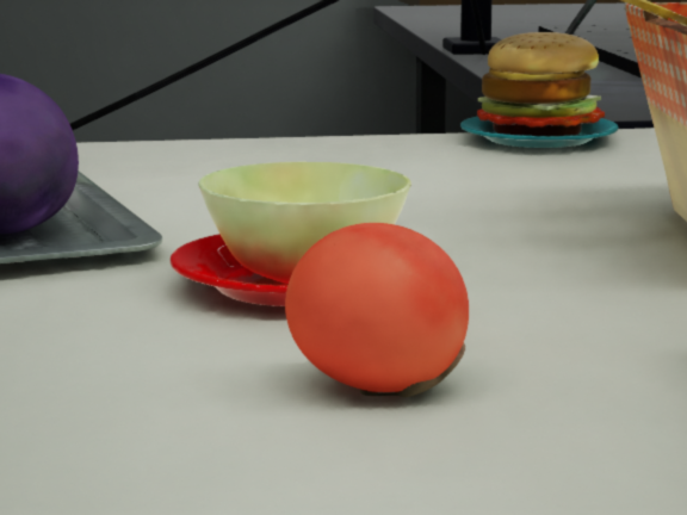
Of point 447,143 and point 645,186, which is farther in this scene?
point 447,143

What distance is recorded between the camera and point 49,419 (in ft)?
1.285

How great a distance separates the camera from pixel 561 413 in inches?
15.51

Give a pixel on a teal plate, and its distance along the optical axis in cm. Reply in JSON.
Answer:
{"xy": [484, 128], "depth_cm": 86.6}

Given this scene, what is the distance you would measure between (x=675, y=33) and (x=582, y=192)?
0.159 meters

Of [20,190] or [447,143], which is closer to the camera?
[20,190]

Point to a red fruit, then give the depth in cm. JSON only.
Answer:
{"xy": [385, 297], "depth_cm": 38.2}

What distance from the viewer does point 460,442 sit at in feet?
1.222

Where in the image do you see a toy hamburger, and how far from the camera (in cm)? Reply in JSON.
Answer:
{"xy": [515, 60], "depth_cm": 81.9}

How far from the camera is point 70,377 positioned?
16.80 inches

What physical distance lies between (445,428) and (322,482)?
50 mm

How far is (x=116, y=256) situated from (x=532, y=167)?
0.286 meters

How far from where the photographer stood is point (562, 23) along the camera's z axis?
1.749 m

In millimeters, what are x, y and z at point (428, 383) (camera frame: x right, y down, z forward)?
(26, 38, 402)

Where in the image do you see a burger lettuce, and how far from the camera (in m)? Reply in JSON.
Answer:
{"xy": [569, 111], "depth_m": 0.819}

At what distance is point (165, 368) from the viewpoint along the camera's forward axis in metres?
0.434

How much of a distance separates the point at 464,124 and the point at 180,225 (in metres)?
0.277

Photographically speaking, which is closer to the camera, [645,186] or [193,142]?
[645,186]

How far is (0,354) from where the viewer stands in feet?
1.473

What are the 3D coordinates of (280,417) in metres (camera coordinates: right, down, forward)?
(-0.018, 0.047, 0.392)

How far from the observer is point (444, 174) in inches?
29.46
